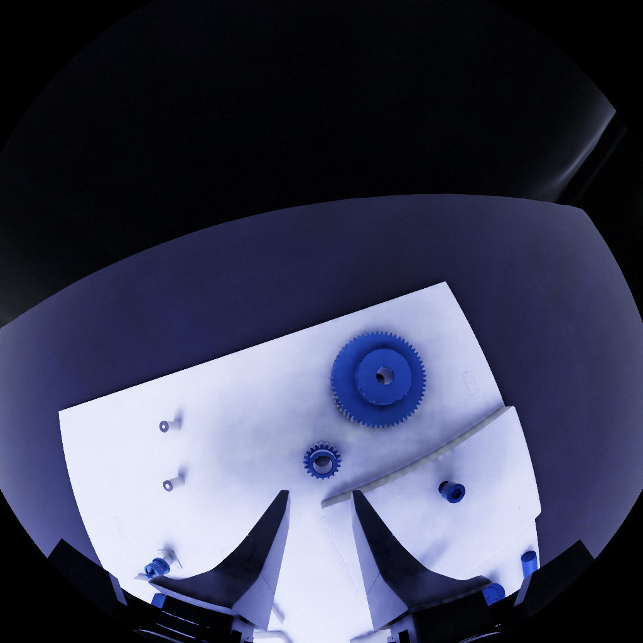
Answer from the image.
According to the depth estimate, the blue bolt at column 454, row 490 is 10.8 cm from the camera.
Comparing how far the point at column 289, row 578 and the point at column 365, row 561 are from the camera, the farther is the point at column 289, row 578.
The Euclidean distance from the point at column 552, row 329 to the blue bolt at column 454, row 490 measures 19.7 cm.
